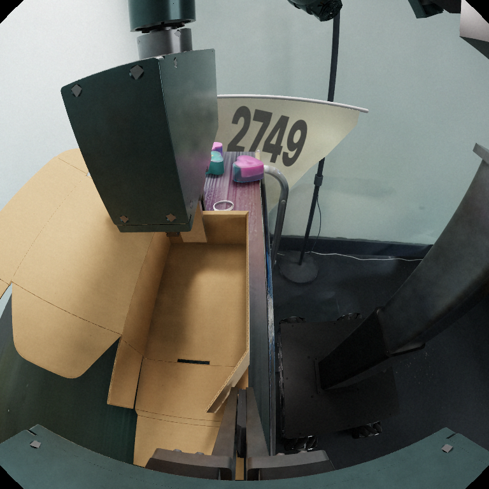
Going 7.8 centimetres along the direction the fingers point: short of the pink heart candle at pixel column 244, row 170 still? Reply YES or NO. YES
How far ahead, along the approach direction, is the surface at column 454, row 233 from the gripper fingers in centimetres? Spell it out. twelve centimetres
Move the jaws to point at the surface at column 219, row 283: how far each way in centimetres? Spell it out. two centimetres to the left and eight centimetres up
